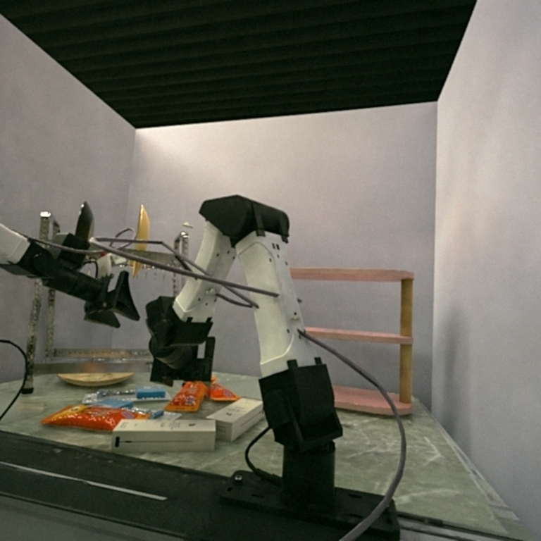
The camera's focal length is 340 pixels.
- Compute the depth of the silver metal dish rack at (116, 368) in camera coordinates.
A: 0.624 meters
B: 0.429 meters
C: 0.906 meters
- C: 0.906 meters
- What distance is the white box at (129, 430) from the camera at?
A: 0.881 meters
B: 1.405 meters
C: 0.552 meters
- C: 0.552 meters
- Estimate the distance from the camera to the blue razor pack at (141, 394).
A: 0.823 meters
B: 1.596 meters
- A: 0.823 meters
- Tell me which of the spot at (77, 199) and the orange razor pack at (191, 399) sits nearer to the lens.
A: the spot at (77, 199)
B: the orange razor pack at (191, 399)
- B: the orange razor pack at (191, 399)
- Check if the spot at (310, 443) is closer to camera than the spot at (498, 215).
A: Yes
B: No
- A: Yes
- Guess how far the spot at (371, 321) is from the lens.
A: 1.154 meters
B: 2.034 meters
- A: 1.154 meters
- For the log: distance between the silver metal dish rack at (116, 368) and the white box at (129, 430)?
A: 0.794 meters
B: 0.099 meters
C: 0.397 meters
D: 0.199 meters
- C: 0.397 meters
